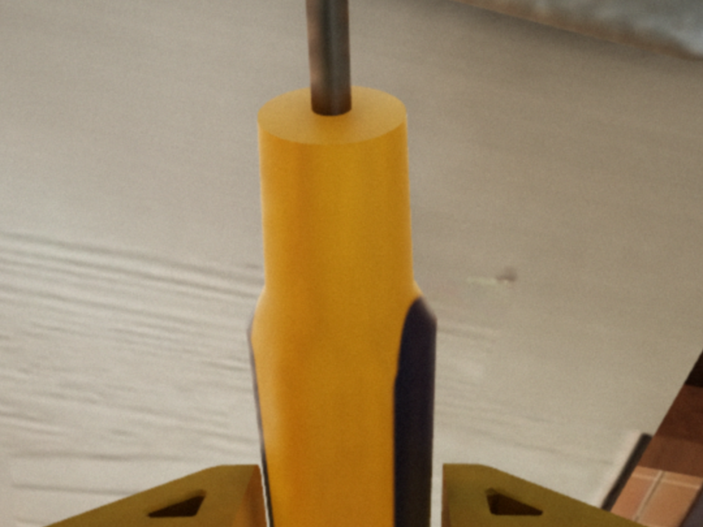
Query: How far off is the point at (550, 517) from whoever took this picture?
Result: About 0.076 metres
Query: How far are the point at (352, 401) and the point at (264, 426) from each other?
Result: About 0.012 metres
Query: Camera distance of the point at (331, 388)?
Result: About 0.069 metres
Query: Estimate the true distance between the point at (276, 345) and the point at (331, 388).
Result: About 0.006 metres
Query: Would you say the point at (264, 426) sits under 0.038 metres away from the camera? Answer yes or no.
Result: No
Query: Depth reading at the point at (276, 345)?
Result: About 0.070 metres
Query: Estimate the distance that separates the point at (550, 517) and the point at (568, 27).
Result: About 0.074 metres
